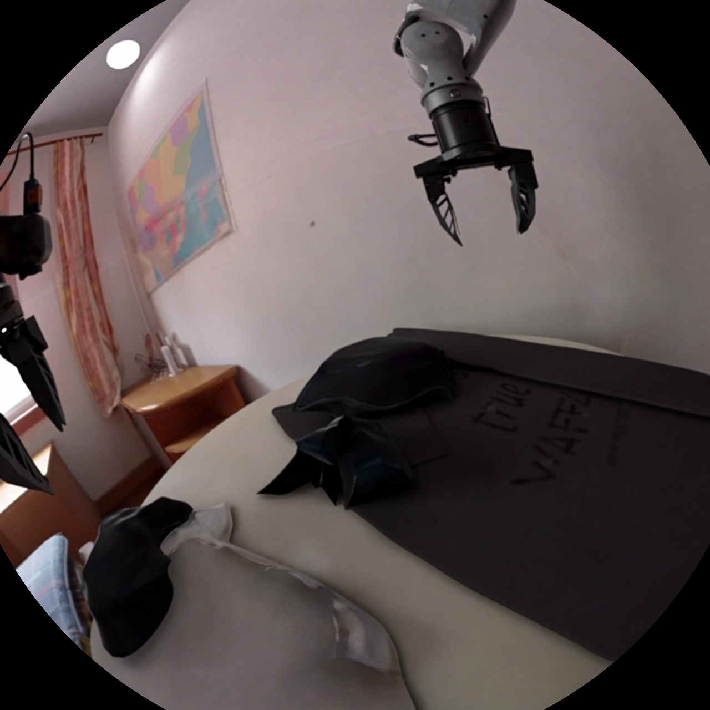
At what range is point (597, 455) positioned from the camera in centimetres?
18.8

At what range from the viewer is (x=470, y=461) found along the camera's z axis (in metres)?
0.253

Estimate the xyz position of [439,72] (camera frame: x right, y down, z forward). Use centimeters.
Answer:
(9.3, -31.1, 18.1)

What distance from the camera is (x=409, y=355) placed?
0.364m

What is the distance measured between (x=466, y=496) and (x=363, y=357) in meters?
0.221

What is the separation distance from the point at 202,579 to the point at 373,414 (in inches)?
11.21

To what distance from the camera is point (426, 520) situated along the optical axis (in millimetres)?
205

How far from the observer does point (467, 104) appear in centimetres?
19.7

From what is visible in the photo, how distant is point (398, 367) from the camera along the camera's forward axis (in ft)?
1.159

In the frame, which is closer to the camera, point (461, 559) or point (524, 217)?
point (461, 559)

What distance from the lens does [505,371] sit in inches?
14.60

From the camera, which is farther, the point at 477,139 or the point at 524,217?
the point at 524,217

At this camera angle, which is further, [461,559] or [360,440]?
[360,440]

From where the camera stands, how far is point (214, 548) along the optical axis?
18.9cm

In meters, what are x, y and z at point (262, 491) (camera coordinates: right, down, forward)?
(-0.105, 0.153, 0.274)

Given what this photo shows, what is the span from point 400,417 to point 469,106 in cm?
39.2

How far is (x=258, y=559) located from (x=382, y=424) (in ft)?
0.725

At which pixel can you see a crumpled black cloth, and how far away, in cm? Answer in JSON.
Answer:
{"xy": [118, 547], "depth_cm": 14.3}
